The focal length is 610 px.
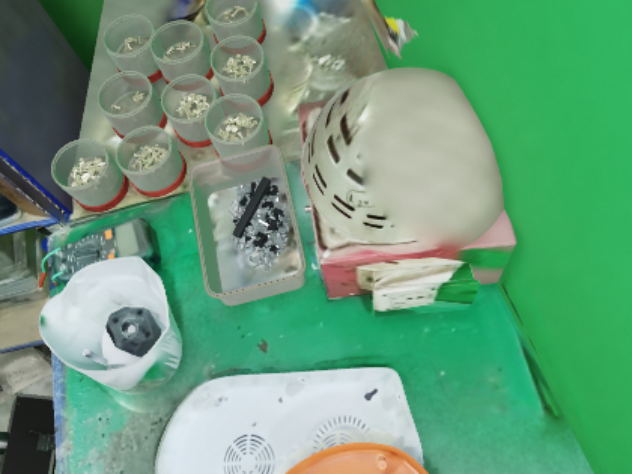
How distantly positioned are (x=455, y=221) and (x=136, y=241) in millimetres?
410

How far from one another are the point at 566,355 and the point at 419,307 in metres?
0.17

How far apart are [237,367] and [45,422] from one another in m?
0.51

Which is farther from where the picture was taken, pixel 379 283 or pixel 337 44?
pixel 337 44

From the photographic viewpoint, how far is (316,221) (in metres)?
0.66

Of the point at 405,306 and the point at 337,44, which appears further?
the point at 337,44

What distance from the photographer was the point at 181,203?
2.761 ft

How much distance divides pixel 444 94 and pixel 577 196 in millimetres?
208

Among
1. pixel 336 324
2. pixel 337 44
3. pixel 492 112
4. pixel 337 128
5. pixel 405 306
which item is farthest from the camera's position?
pixel 337 44

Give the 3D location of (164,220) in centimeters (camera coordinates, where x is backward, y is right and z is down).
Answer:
(-83.4, -20.7, -2.3)

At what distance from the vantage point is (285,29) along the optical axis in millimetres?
920

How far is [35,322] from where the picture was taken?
1.25 meters

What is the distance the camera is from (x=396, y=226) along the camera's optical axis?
60.2 centimetres

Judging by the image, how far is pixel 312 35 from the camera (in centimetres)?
91.0

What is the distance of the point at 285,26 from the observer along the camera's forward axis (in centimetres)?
92.3

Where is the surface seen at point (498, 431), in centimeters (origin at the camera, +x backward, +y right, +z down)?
(-68.0, 20.4, 21.6)

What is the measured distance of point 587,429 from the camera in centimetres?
63.3
